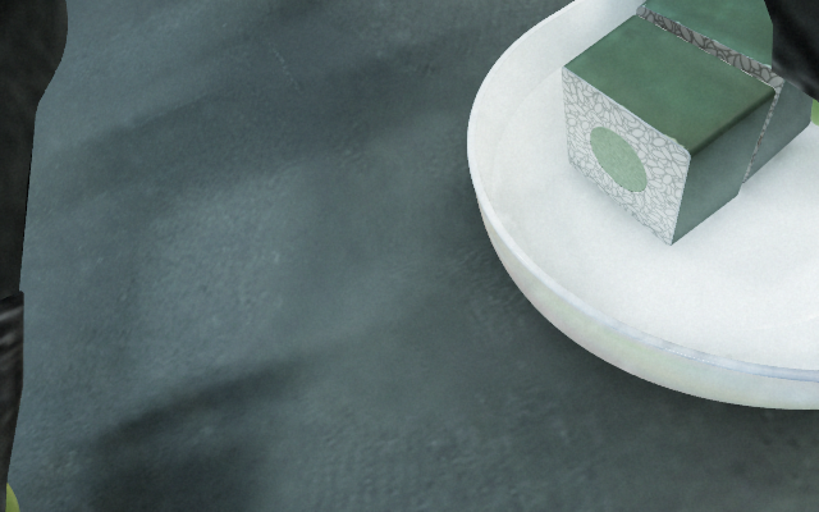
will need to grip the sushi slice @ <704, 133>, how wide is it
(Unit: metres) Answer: 0.047
